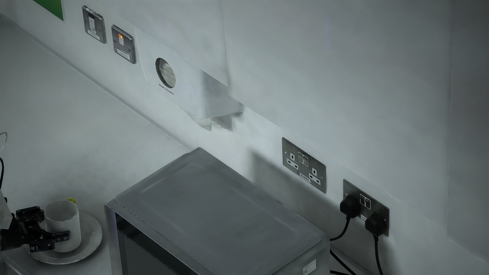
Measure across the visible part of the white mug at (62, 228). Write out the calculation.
Physical span ≈ 12.6 cm
Edges: (59, 199), (66, 251)
Apparent span = sqrt((66 - 59)^2 + (251 - 199)^2) = 52 px
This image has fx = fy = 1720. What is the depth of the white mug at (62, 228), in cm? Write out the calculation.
Depth = focal length * physical span / apparent span = 1720 * 12.6 / 52 = 416.8 cm
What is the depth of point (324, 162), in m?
3.94
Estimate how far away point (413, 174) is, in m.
3.19
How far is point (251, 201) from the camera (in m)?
3.85
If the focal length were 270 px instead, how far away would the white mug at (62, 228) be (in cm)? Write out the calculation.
Depth = focal length * physical span / apparent span = 270 * 12.6 / 52 = 65.4 cm
